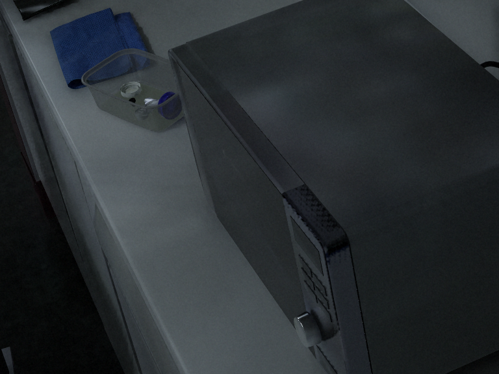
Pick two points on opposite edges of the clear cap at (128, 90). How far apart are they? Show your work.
Actual span ~ 3.2 cm
Opposite edges: (120, 93), (140, 86)
Span in pixels = sqrt((140 - 120)**2 + (93 - 86)**2) = 21 px
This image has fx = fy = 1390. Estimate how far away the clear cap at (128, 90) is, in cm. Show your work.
Distance = focal length * actual span / span in pixels = 1390 * 3.2 / 21 = 211.8 cm
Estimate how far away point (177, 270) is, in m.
1.76
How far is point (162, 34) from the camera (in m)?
2.24
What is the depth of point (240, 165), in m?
1.55
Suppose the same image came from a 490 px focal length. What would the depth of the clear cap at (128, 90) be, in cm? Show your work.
Distance = focal length * actual span / span in pixels = 490 * 3.2 / 21 = 74.7 cm
